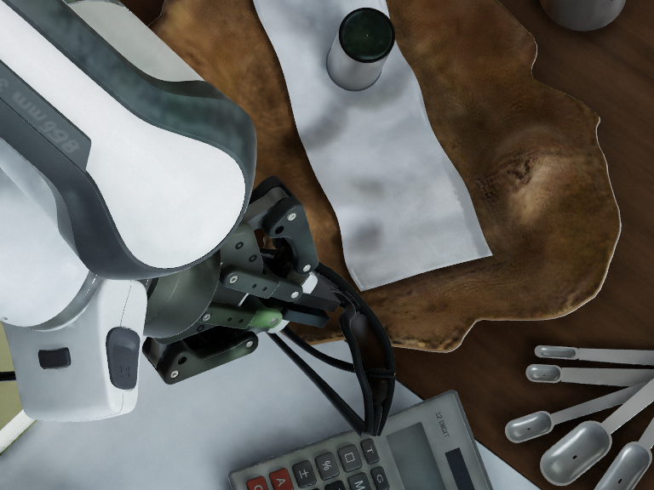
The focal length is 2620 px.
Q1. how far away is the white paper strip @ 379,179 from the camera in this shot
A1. Estimated at 5.2 ft.

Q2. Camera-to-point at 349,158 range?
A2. Maybe 5.2 ft.

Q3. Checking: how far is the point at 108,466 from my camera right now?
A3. The camera is 5.1 ft from the point at 108,466.

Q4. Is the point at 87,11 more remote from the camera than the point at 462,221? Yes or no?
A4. no

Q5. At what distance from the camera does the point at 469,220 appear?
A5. Somewhere near 5.1 ft.

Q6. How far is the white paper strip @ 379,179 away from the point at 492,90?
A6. 0.3 ft

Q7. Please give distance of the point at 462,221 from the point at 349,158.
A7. About 0.3 ft.

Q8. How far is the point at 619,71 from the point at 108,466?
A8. About 1.3 ft apart.

